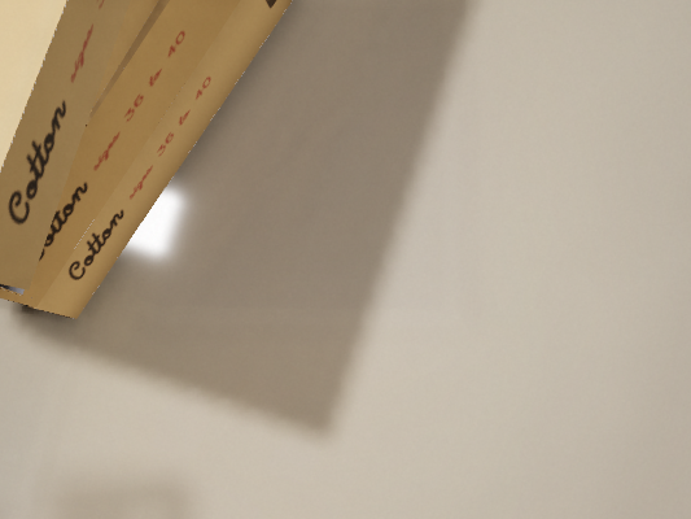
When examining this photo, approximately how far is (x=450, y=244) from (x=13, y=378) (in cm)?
15.3

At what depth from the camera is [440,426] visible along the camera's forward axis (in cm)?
29.0

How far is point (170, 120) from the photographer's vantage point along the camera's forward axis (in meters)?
0.288

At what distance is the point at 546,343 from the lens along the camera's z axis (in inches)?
11.45

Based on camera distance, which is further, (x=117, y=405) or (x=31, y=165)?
(x=117, y=405)

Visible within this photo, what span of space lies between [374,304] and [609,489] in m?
0.095

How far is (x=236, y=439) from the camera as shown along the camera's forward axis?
0.296 metres

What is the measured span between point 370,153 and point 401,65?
0.033 metres

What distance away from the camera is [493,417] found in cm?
28.9

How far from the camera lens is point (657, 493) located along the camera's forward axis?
0.280 meters

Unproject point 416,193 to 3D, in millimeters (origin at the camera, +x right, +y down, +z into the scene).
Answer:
(24, -22, 303)

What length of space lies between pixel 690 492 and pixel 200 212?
7.18 inches

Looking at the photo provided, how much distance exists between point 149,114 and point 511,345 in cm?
13.4

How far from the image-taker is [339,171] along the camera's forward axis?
0.306 metres

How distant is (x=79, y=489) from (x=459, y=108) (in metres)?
0.178

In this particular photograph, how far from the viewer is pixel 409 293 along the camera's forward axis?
0.976 feet

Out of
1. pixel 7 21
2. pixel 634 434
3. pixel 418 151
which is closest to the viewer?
pixel 7 21

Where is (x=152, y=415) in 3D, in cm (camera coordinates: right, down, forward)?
(-6.3, 5.1, 29.9)

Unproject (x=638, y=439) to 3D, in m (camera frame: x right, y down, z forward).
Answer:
(0.092, 0.057, 0.283)

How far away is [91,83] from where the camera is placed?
19.9 centimetres

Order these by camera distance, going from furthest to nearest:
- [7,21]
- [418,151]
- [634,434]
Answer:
[418,151], [634,434], [7,21]

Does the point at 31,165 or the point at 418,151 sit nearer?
the point at 31,165
